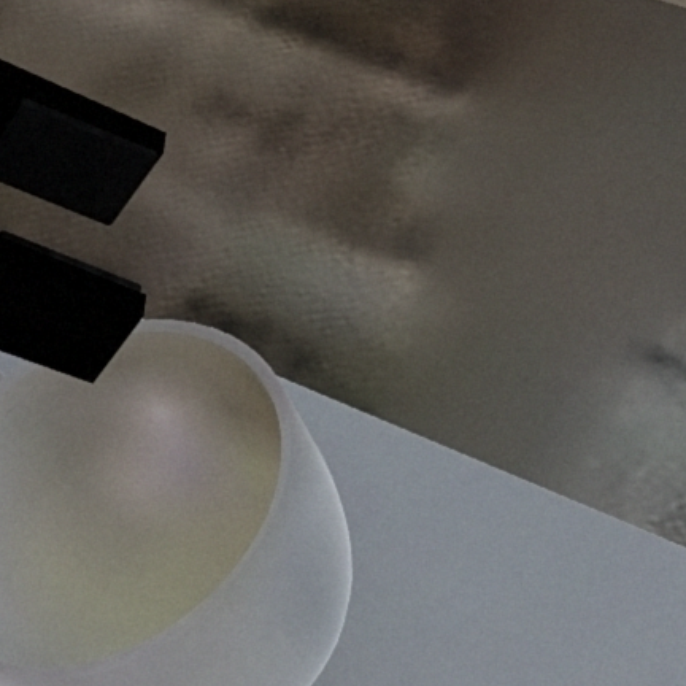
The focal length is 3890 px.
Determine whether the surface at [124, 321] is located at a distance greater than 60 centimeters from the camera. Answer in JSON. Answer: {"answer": true}
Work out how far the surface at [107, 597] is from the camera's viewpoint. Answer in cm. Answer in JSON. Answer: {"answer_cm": 98.3}
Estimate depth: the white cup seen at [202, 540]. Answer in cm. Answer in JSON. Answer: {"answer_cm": 98.3}
